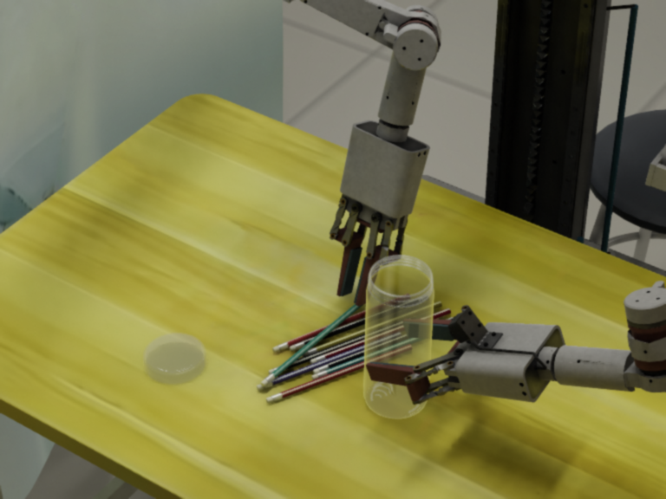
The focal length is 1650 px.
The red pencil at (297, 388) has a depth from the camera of 6.0 feet.
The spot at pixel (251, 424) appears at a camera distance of 5.9 feet.
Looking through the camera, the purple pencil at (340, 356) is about 6.1 feet away.
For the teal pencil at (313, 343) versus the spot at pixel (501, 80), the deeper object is the spot at pixel (501, 80).
